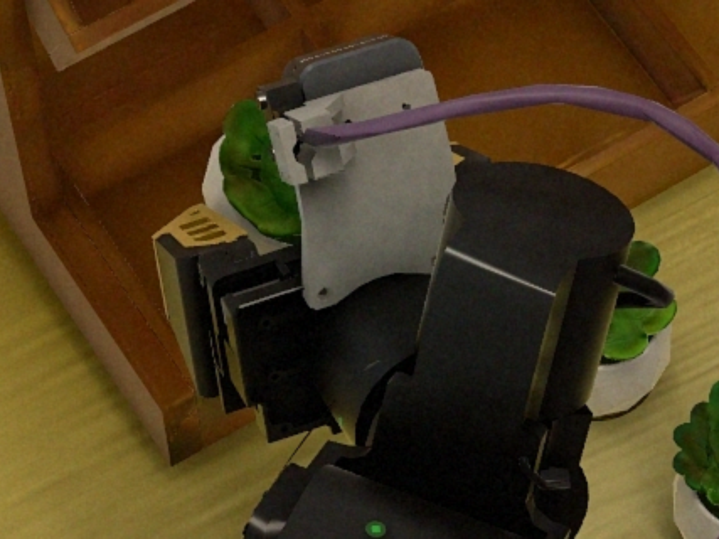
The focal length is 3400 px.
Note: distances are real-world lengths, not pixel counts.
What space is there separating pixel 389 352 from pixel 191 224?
12.1cm

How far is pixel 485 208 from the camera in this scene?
39.98 inches

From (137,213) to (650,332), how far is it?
23.2 centimetres

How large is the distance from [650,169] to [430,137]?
1.088ft

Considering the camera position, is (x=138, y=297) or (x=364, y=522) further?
(x=138, y=297)

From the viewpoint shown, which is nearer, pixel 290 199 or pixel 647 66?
pixel 290 199

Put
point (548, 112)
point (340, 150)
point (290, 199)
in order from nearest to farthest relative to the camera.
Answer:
point (340, 150)
point (290, 199)
point (548, 112)

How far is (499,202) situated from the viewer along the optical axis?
1020 millimetres

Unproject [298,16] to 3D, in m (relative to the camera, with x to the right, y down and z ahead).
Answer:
(-0.025, -0.107, 1.428)

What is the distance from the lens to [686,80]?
142.0 cm

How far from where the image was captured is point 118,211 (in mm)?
1430

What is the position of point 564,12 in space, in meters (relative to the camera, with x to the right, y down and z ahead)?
(0.089, -0.112, 1.474)

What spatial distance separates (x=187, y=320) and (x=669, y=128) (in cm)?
19.5

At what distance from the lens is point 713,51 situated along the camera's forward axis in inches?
57.59

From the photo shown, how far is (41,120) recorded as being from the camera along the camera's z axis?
1.330 metres

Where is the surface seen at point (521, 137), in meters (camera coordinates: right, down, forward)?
(0.069, -0.056, 1.444)

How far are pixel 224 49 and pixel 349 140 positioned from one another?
429 mm

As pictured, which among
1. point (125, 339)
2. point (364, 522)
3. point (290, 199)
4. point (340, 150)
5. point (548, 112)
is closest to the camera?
point (364, 522)

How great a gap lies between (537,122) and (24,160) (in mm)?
233

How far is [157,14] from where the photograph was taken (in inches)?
49.09

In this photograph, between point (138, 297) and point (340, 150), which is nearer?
point (340, 150)

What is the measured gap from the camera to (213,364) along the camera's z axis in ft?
3.795

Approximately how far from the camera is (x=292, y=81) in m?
1.090
